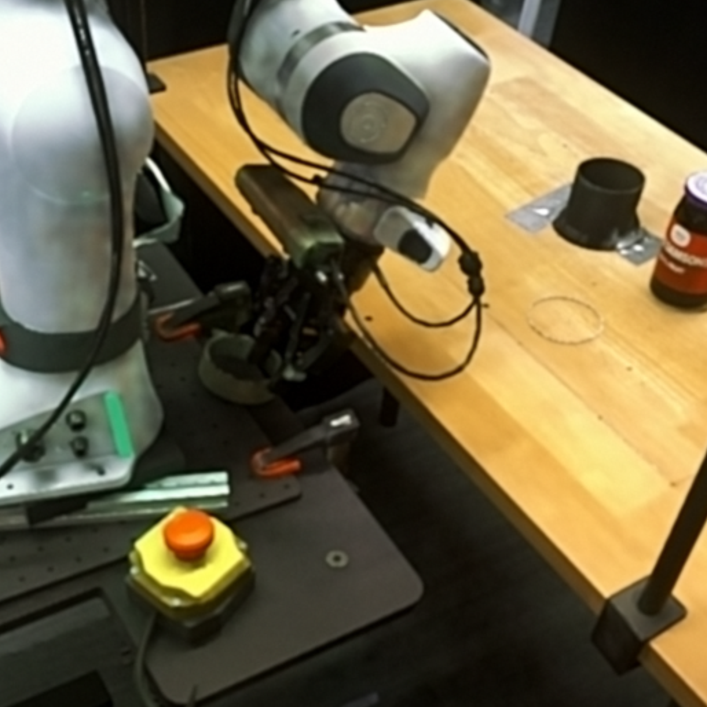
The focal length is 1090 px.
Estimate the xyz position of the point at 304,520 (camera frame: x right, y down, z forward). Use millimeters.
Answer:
(-45, 154, 986)

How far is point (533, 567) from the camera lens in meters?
2.06

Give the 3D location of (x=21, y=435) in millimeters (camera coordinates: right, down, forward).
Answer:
(-275, 68, 880)

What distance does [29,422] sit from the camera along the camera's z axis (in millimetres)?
880

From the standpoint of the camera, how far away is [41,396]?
0.88 meters

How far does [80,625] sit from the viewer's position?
1863 mm

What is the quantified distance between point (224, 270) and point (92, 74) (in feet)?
4.32

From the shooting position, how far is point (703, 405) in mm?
1129

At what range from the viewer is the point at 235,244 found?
1.96 metres

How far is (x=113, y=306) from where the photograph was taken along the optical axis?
749 millimetres

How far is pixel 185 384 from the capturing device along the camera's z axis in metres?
1.10

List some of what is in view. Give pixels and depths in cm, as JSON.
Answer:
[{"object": "stop button", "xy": [208, 563], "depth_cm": 86.2}, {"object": "dark jar", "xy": [689, 273], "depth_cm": 121.2}, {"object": "black bottle holder", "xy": [611, 198], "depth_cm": 129.5}]

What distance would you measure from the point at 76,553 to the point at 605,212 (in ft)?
2.39
